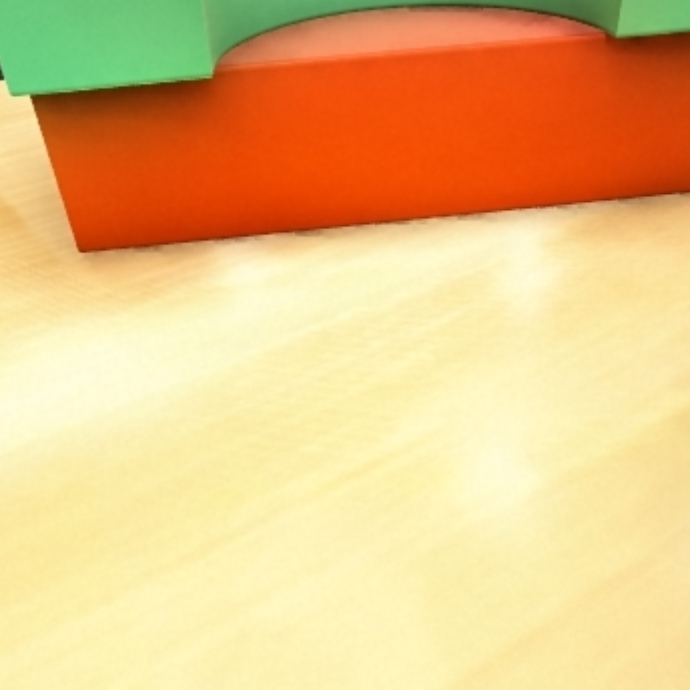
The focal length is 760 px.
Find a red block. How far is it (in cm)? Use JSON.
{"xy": [462, 143], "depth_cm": 15.8}
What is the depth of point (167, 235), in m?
0.164
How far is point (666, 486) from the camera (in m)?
0.105
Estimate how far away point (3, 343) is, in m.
0.140
